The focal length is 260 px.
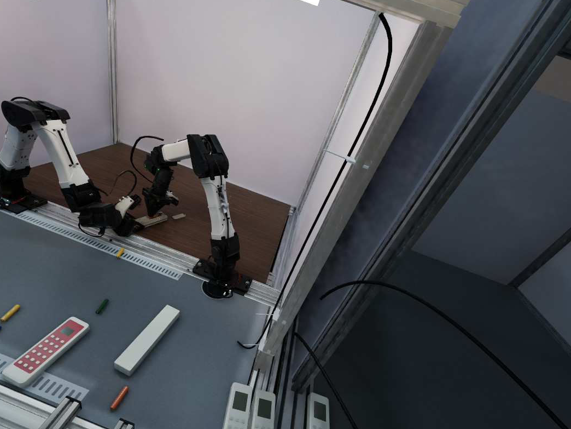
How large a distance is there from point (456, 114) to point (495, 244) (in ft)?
4.932

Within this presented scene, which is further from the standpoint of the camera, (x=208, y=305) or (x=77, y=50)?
(x=77, y=50)

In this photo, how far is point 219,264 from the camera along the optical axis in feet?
2.603

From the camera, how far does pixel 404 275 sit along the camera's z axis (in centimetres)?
128.1

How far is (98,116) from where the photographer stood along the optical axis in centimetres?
139.0

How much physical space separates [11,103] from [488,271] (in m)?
2.202

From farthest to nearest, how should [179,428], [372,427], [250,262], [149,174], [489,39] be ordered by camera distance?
1. [149,174]
2. [250,262]
3. [372,427]
4. [179,428]
5. [489,39]

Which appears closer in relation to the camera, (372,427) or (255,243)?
(372,427)

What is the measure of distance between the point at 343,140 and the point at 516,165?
3.352ft

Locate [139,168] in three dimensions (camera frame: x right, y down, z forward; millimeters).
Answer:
(-781, -236, 1322)

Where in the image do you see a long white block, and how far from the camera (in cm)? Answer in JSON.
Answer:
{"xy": [149, 336], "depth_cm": 58.2}

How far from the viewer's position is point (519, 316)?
4.306 ft

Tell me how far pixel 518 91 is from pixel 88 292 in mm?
925

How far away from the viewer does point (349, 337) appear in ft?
2.730

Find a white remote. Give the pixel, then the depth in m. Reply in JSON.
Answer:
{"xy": [240, 400], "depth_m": 0.540}

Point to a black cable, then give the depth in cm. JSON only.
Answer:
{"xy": [390, 50], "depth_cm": 33.9}

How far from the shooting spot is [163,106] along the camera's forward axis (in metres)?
1.438

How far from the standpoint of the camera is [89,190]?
74.5 centimetres

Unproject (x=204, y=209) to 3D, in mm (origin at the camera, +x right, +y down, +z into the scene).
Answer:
(-394, -19, 1196)

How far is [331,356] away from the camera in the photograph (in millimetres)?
746
